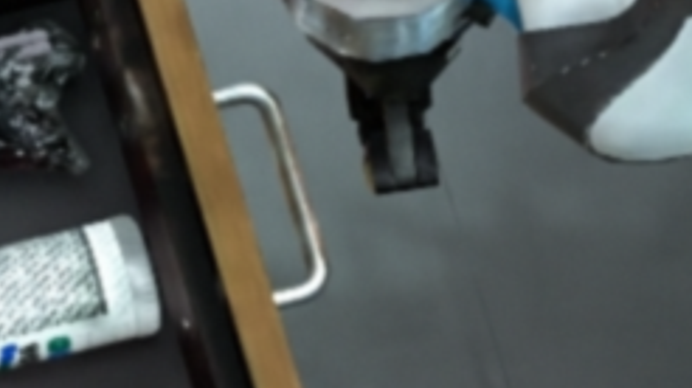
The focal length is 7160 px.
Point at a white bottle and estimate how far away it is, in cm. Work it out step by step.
Pixel: (4, 302)
Edge pixels: (17, 241), (47, 359)
Span in the image = √((47 − 17)² + (359 − 241)²) = 122 px
Actual span ≈ 5.2 cm
Depth = focal length × actual span / span in the image = 7160 × 5.2 / 122 = 305.2 cm
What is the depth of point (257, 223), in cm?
388.9
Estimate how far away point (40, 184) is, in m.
3.139
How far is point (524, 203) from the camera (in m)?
3.892
